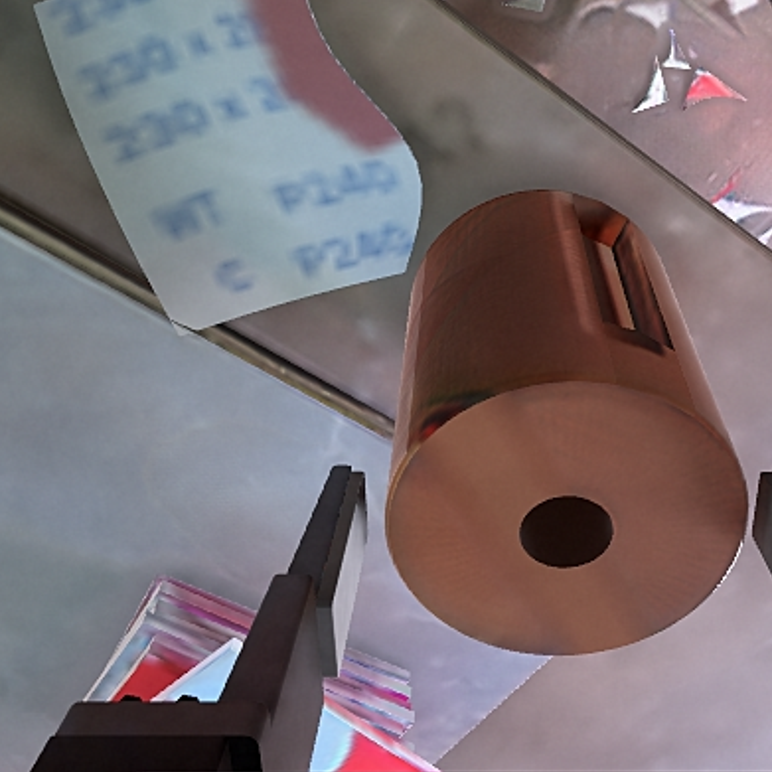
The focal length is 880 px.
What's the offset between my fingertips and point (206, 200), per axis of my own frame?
9.6 cm left; 5.5 cm up; 7.1 cm forward
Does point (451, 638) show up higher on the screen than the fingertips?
no
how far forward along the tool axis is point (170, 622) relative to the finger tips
5.9 cm
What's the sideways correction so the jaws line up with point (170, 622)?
12.1 cm left
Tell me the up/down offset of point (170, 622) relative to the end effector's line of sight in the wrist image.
8.3 cm down
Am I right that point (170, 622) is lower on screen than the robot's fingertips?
yes
